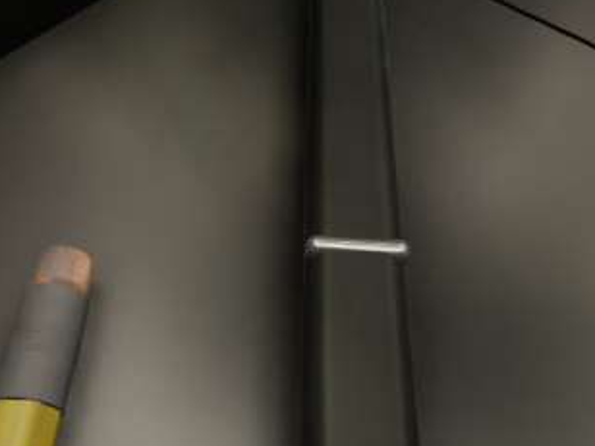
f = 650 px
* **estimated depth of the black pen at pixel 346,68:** 3.8in.
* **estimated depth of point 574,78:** 4.4in.
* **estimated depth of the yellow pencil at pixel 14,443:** 2.5in.
